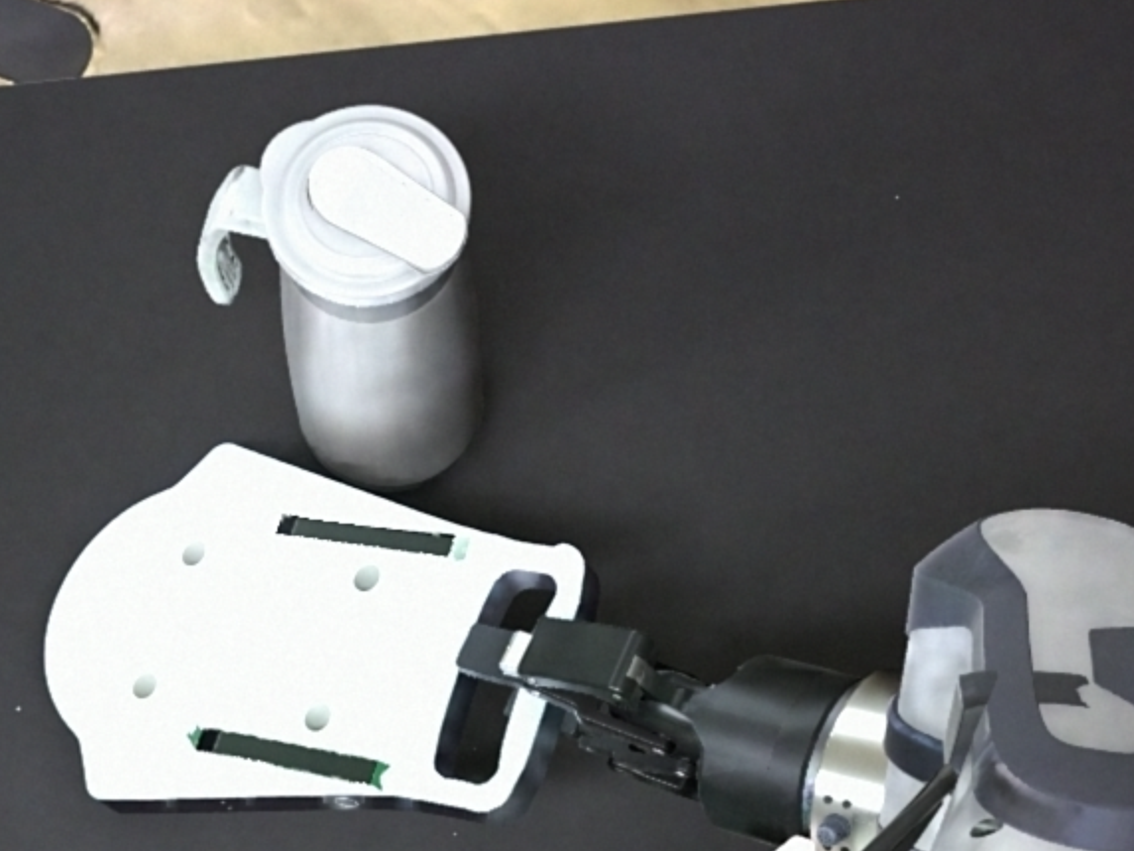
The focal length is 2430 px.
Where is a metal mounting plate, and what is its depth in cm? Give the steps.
Pixel: (274, 566)
Edge pixels: (265, 811), (361, 491)
Size in the image = √((361 - 265)² + (811 - 491)²) = 334 px
True size ≈ 15.9 cm
Depth = focal length × true size / size in the image = 2430 × 15.9 / 334 = 115.7 cm
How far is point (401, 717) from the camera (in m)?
1.089
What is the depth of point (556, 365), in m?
1.238
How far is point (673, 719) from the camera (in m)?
0.976
